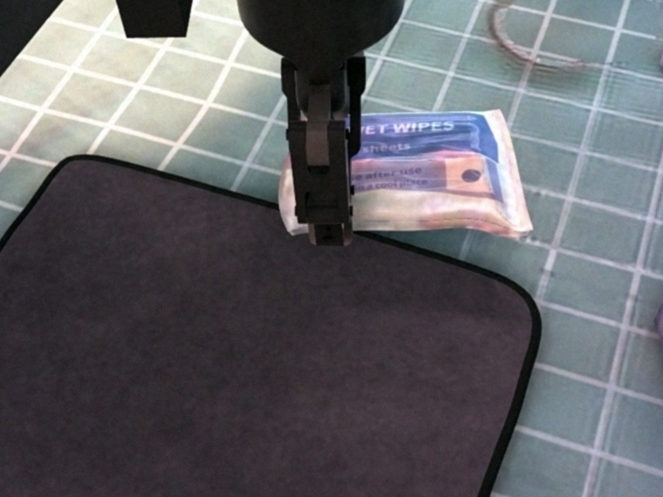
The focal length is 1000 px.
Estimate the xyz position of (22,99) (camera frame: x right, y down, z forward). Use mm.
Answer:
(-203, -97, 653)

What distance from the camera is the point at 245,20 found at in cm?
43.4

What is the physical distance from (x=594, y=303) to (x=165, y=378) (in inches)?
9.35

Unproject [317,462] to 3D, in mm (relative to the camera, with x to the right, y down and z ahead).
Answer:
(-7, 106, 493)

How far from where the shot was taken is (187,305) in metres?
0.549

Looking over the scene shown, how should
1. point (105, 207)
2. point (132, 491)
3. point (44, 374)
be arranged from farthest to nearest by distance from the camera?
point (105, 207) → point (44, 374) → point (132, 491)

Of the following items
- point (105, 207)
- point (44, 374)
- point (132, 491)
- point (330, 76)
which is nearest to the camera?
point (330, 76)

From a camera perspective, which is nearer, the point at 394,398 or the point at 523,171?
the point at 394,398

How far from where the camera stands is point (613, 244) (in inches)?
22.61

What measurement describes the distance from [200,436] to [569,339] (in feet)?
0.666

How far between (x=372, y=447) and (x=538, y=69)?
0.296 m

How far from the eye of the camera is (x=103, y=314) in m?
0.547

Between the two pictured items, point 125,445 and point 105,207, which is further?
point 105,207

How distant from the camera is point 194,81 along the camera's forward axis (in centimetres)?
66.0

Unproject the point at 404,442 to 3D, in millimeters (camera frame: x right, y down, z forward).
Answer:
(36, 97, 498)

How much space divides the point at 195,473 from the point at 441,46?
0.340 metres

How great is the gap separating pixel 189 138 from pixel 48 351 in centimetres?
17.0

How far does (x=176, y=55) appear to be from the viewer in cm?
67.5

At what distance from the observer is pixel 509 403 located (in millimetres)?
510

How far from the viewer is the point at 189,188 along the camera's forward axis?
0.599 metres

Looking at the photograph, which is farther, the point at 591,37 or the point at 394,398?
the point at 591,37

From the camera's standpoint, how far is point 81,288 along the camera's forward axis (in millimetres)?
557

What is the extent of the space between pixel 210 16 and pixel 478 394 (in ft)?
1.119
